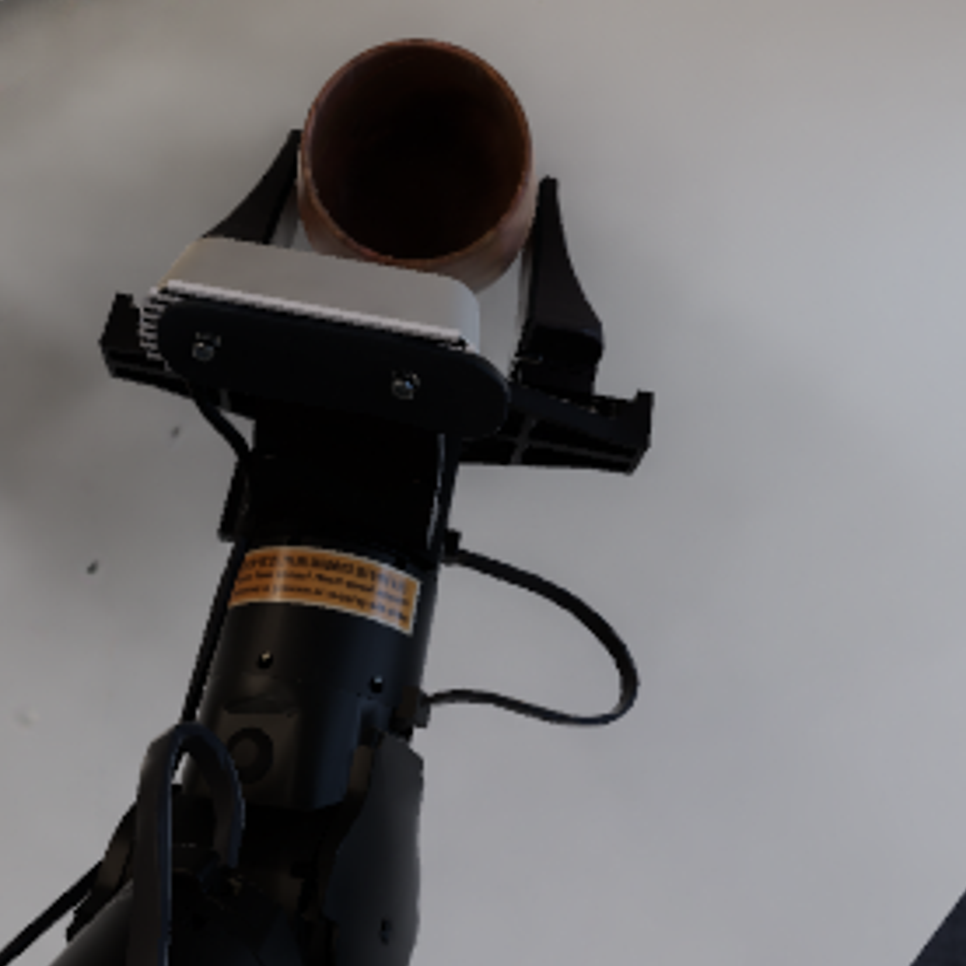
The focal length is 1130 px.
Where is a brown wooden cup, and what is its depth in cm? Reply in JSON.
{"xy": [393, 166], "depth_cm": 39.1}
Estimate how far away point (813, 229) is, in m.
0.403
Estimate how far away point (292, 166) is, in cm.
35.9
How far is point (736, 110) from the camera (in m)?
0.404
